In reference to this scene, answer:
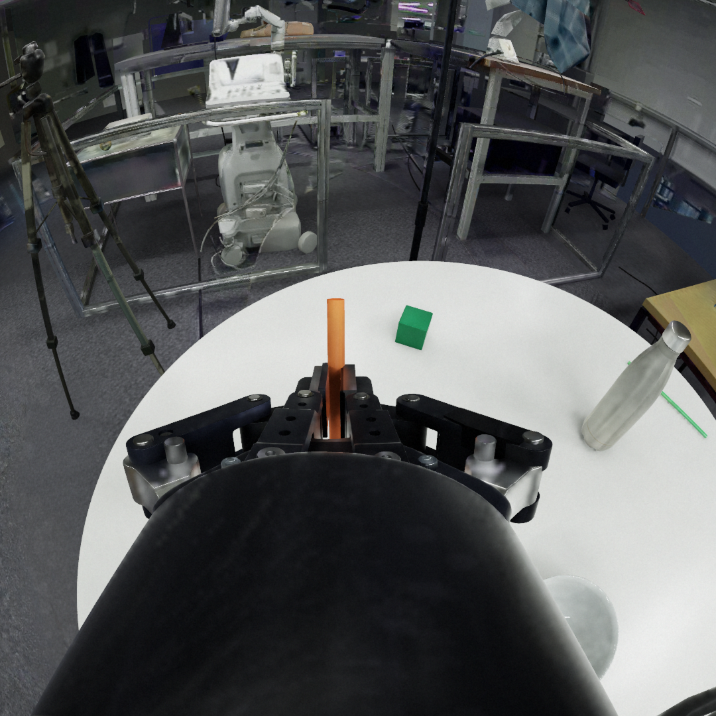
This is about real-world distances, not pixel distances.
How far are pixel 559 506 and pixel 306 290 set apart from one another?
594 mm

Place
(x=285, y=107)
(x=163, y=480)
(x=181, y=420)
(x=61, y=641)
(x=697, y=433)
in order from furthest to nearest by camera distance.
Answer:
(x=285, y=107) > (x=61, y=641) > (x=697, y=433) > (x=181, y=420) > (x=163, y=480)

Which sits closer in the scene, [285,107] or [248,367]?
[248,367]

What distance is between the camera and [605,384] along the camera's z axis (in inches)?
25.06

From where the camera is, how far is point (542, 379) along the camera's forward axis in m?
0.636

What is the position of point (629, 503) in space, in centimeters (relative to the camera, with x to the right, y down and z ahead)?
(43.4, 23.6, 47.8)

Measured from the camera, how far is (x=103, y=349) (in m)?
1.529

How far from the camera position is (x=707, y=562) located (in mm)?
393

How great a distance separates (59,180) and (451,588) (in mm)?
1177

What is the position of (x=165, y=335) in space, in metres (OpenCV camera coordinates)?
(-0.886, -0.096, 1.613)

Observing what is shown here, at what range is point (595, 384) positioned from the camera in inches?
25.05

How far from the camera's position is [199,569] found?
0.099 feet

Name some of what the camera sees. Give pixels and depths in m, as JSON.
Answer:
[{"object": "green cube", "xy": [408, 326], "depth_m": 0.632}, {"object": "grey metal bottle", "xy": [628, 410], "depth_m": 0.455}]

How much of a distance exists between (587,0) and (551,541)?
4.108 ft

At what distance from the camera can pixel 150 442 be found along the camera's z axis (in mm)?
96

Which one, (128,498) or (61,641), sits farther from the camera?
(61,641)

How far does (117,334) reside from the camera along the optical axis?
1.595 meters

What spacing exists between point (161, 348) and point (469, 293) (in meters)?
1.365
